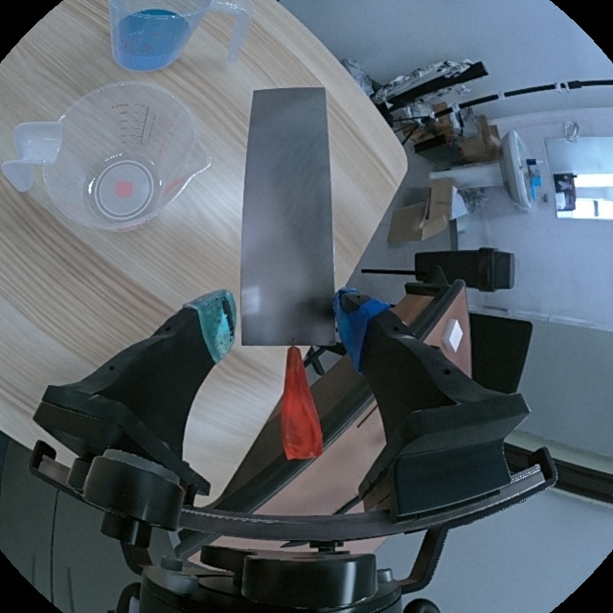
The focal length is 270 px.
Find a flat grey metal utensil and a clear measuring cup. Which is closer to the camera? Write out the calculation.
Flat grey metal utensil: pixel (299, 153), depth: about 12.4 cm
Clear measuring cup: pixel (147, 133), depth: about 14.8 cm
Depths: 12.4 < 14.8
Closer to the camera: flat grey metal utensil
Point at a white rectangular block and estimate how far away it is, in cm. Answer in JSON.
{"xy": [448, 335], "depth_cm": 46.3}
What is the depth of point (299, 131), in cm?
12.4
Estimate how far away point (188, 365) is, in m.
0.089
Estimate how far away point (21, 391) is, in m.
0.130
